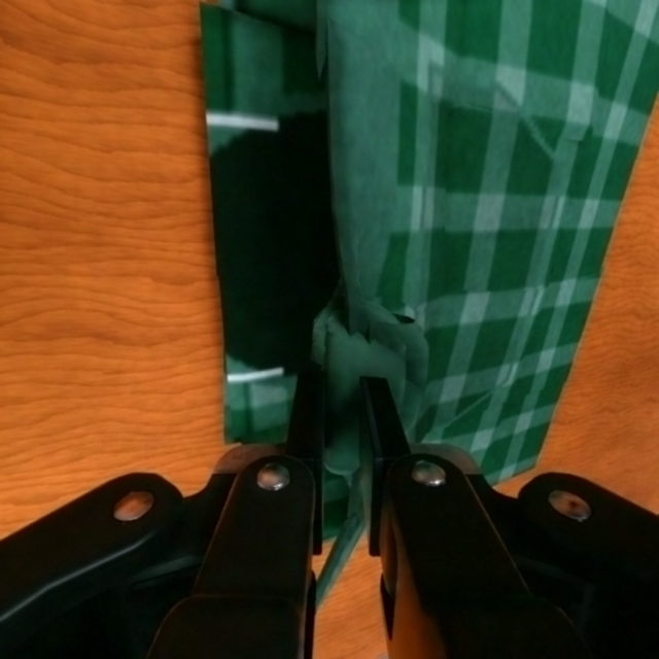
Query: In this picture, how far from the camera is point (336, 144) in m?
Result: The camera is 0.087 meters from point (336, 144).
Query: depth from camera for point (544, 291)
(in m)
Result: 0.180 meters or so.
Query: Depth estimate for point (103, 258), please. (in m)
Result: Depth: 0.114 meters.
